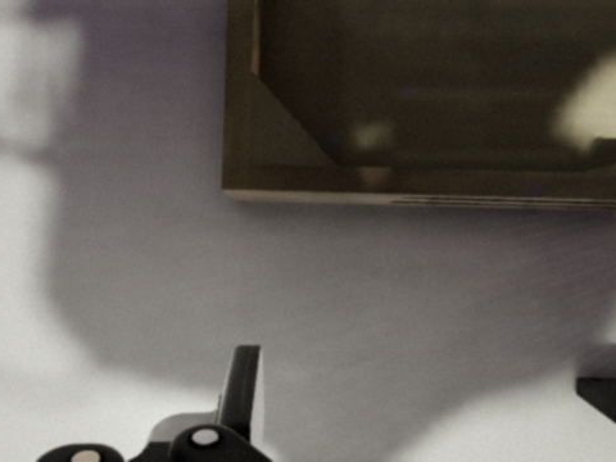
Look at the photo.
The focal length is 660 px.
pixel (399, 335) distance from lens ... 265 millimetres
pixel (525, 12) distance from lens ... 268 millimetres
pixel (542, 413) distance from lens ... 266 millimetres
pixel (454, 293) distance from lens ... 266 millimetres
pixel (196, 268) distance from lens ... 263 millimetres
pixel (496, 196) distance from lens ... 216 millimetres
pixel (581, 452) observed depth ... 267 millimetres
